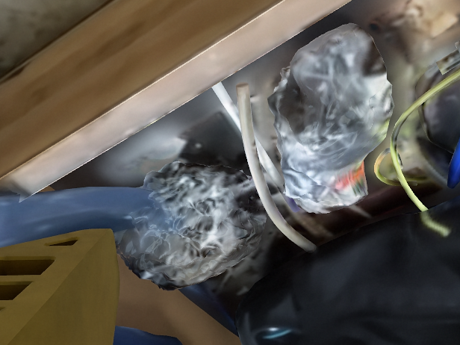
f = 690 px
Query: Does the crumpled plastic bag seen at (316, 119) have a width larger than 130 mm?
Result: no
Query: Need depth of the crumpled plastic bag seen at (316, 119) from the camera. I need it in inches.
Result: 13.7
